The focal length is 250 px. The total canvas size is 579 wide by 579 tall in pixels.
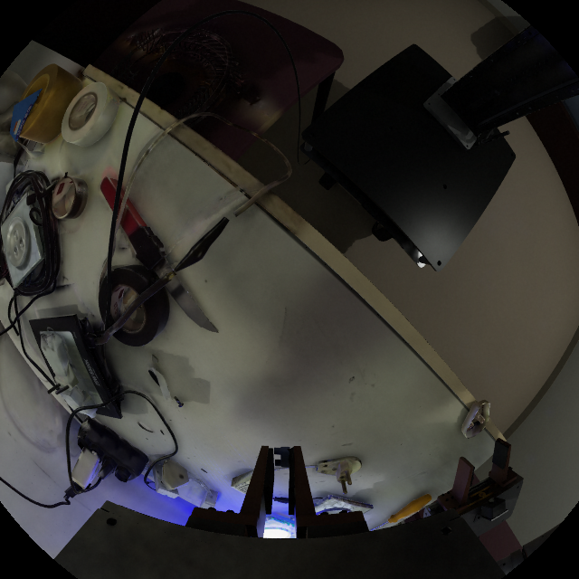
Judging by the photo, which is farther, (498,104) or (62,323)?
(498,104)

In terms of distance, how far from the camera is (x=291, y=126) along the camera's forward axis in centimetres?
81.1

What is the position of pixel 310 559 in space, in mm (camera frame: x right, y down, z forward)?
(7, 87, 45)

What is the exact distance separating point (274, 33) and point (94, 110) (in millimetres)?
477

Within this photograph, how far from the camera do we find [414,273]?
930 mm

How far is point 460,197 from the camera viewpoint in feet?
1.63

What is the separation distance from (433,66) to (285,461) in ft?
2.96

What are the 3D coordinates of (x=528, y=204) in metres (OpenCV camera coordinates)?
(1.320, -0.467, 0.847)

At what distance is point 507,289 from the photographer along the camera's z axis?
0.94 metres

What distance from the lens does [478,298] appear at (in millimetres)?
954

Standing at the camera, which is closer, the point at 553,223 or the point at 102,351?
the point at 102,351

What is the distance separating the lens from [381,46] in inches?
27.70

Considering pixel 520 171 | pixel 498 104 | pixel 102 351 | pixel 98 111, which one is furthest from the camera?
pixel 520 171

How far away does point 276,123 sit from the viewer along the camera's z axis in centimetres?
80.8

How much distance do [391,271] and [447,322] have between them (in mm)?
396

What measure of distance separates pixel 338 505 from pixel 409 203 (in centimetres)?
59.3

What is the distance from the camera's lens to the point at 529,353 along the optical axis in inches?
40.63
